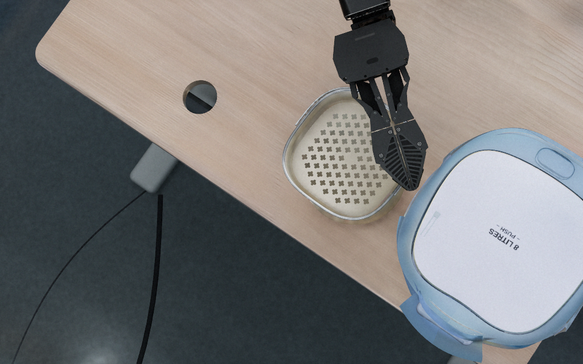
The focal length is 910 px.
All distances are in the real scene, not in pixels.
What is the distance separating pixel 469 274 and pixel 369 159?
1.064 feet

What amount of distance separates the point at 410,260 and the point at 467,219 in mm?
70

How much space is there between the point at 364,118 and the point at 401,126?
181 mm

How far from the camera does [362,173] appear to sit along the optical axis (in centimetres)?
108.9

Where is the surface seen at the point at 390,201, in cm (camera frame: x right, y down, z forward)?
(12.1, 2.3, 110.0)

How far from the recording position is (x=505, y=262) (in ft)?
2.946

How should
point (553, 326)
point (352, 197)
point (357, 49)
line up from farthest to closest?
point (352, 197) > point (357, 49) > point (553, 326)

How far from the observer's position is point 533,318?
886mm

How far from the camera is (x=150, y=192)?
1.895 meters

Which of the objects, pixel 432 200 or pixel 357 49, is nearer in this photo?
pixel 432 200

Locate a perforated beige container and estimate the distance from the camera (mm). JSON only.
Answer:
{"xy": [308, 126], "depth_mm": 1108}

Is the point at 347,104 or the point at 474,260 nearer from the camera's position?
the point at 474,260

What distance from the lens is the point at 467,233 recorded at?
35.75 inches

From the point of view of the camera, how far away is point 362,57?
0.979m

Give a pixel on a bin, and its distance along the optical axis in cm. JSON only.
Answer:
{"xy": [471, 267], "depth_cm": 90.3}

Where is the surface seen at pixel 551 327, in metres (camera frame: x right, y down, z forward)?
(0.254, 0.142, 0.887)

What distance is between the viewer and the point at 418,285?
91.1cm

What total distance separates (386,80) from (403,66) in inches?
0.95

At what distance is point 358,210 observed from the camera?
1.080m
